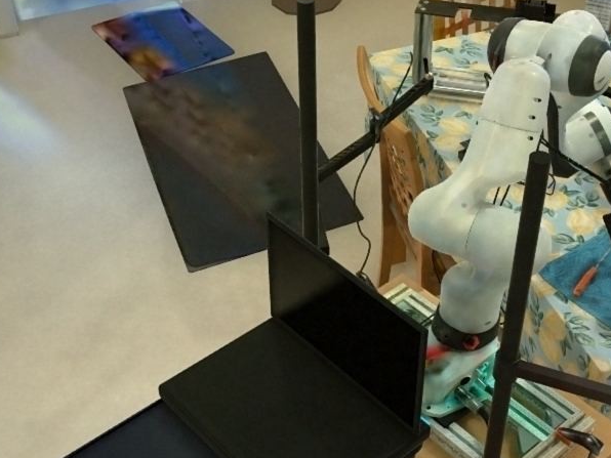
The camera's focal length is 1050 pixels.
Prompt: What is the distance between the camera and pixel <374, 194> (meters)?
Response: 3.87 metres

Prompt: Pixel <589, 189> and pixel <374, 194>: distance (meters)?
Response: 1.31 metres

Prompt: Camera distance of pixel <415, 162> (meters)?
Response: 2.61 metres

